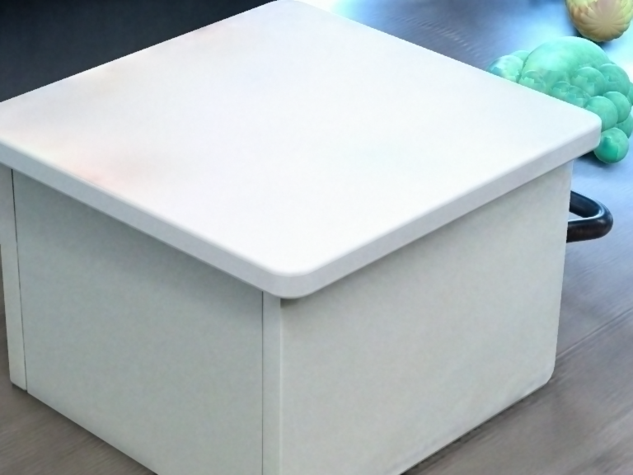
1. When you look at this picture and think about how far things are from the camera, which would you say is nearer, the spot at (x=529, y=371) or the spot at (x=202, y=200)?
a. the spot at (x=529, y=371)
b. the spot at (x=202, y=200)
b
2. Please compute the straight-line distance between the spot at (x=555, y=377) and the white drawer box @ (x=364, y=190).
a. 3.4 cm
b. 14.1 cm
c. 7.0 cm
b
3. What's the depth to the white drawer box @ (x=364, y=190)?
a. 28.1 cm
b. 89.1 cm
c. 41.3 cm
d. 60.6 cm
d
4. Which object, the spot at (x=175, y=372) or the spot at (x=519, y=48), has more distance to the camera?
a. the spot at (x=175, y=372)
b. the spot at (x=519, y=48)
b
